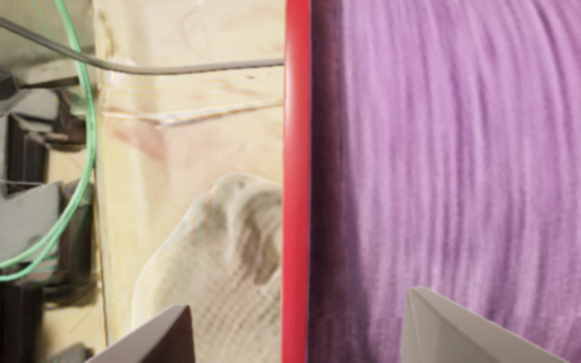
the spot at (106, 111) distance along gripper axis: 0.257 m
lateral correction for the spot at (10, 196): Left
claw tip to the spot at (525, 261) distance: 0.063 m
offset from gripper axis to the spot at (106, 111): Left: 0.122 m; down: 0.030 m
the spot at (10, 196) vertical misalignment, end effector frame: Down: 0.087 m
